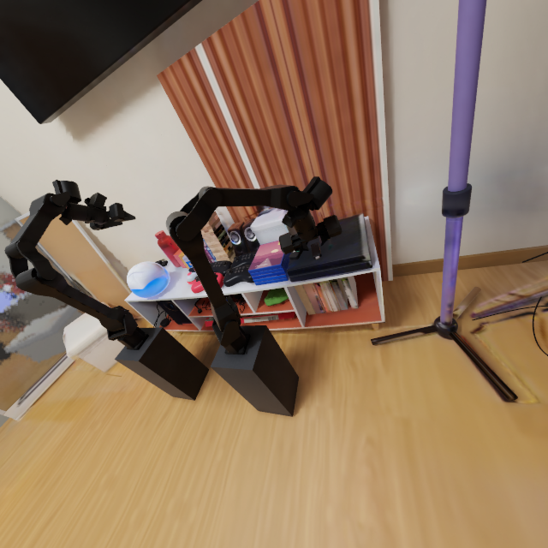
Range to the book near (307, 287)?
=> 0.829 m
Camera-wise, the wooden block tower near (215, 243) or the purple pole near (467, 91), which is closer?
=> the purple pole
How far is the game case near (273, 253) from where the picture was taken?
=> 0.803 m
In this image, which is closer: the surface at (52, 198) or the surface at (228, 205)?
=> the surface at (228, 205)
